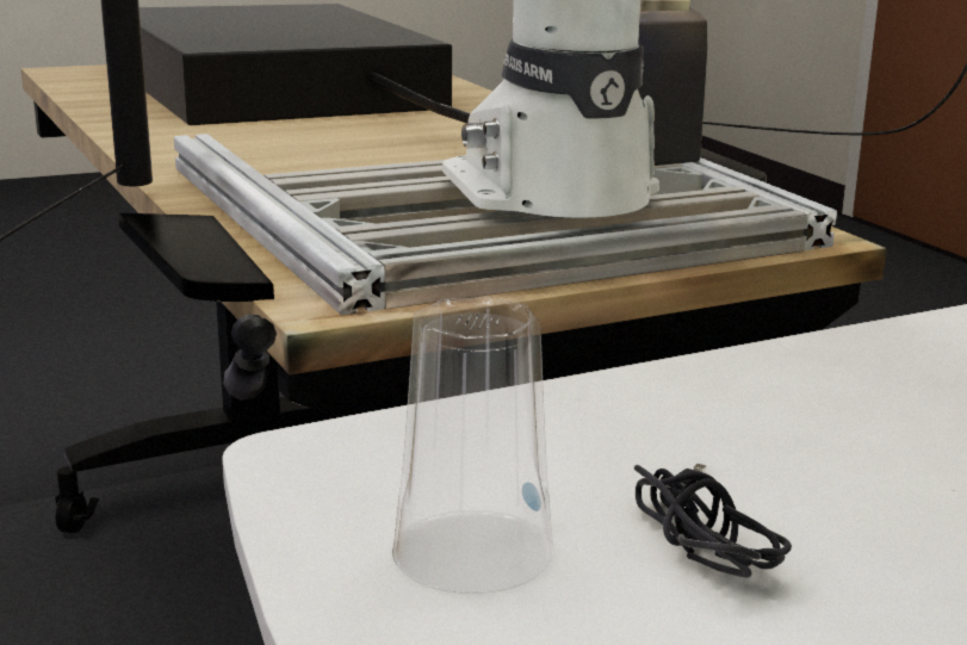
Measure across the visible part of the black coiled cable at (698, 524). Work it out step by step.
True span ≈ 4.3 cm
Opposite edges: (679, 546), (728, 491)
Span in the image = sqrt((728 - 679)^2 + (546 - 491)^2) = 74 px
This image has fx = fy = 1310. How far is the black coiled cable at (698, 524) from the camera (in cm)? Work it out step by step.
Distance = focal length * true span / span in the image = 1310 * 4.3 / 74 = 76.1 cm
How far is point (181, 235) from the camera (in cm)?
116.1
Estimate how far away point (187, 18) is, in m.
1.886
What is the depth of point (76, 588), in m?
2.021
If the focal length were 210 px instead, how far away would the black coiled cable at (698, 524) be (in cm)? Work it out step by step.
Distance = focal length * true span / span in the image = 210 * 4.3 / 74 = 12.2 cm
